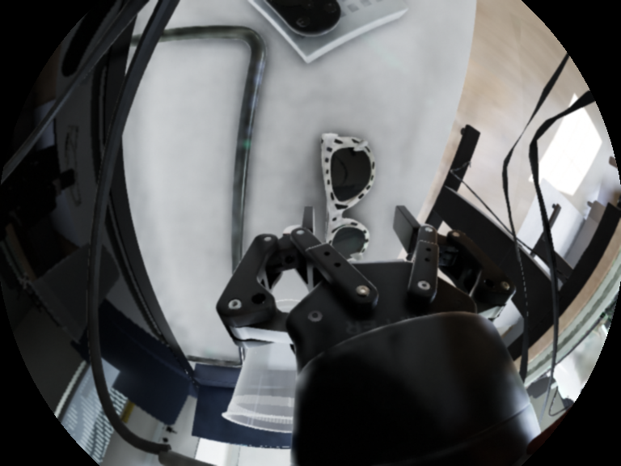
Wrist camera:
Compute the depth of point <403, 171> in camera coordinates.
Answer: approximately 6.4 inches
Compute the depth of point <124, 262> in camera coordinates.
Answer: approximately 5.6 inches
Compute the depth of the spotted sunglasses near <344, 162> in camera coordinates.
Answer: approximately 5.9 inches
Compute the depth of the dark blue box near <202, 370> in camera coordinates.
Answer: approximately 12.5 inches
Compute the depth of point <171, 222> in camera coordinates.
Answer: approximately 7.5 inches
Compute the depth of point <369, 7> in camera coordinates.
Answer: approximately 3.2 inches
